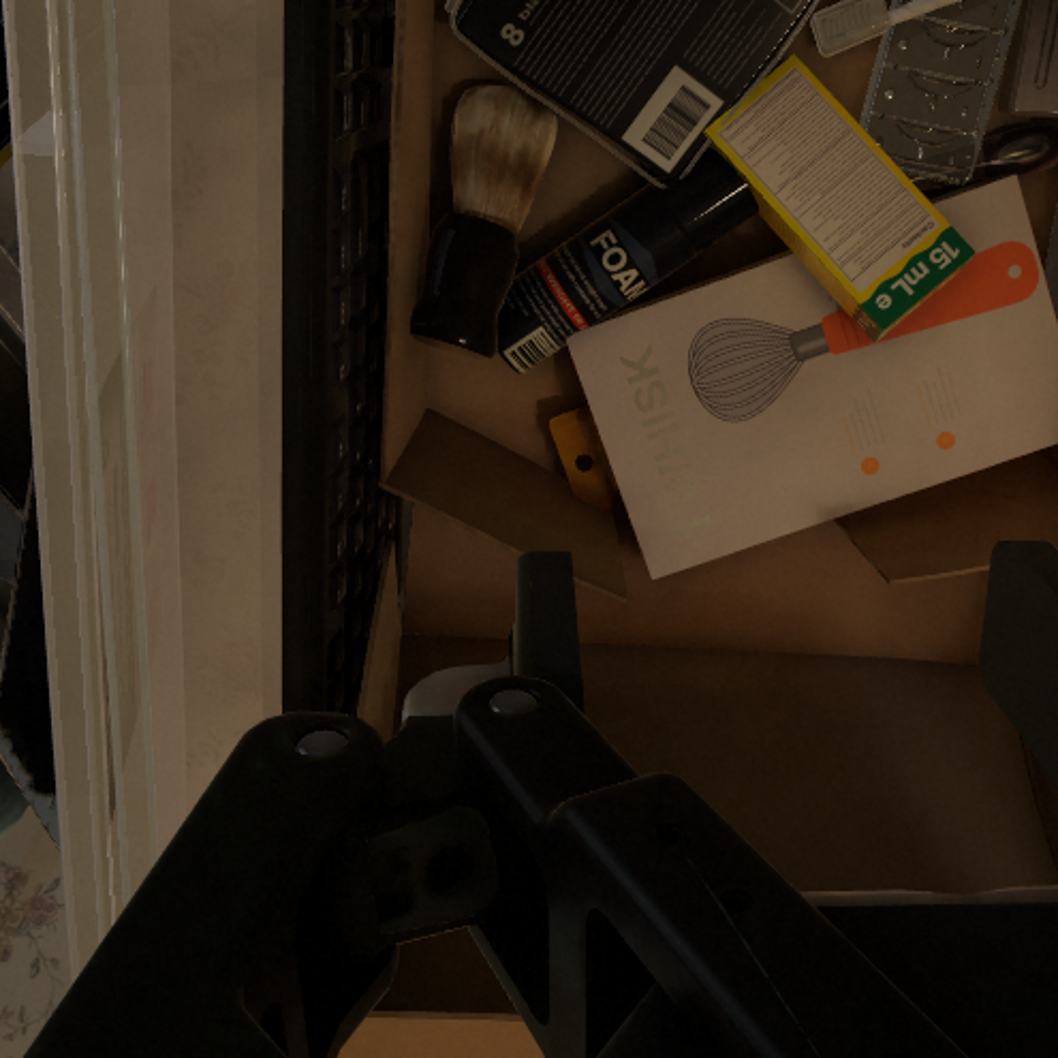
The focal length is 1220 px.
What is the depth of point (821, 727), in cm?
53.3
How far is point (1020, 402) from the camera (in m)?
0.504
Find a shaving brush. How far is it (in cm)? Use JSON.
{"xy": [490, 152], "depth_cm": 48.0}
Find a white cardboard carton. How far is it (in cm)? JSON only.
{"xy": [682, 426], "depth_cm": 51.0}
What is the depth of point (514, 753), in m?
0.112
